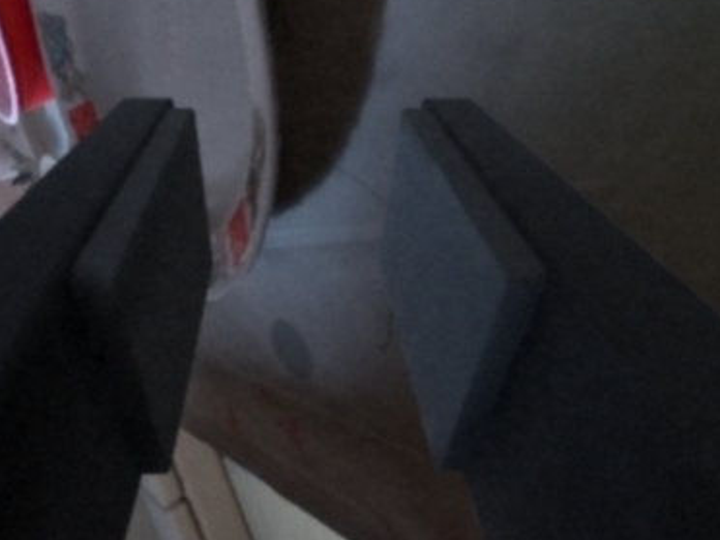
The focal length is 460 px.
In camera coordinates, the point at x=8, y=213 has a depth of 3.3 centimetres.
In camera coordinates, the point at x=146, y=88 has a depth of 22.1 centimetres.
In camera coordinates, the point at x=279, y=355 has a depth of 24.0 centimetres.
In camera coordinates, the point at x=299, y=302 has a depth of 20.8 centimetres.
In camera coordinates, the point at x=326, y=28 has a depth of 14.0 centimetres.
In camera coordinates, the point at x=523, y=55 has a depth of 10.8 centimetres.
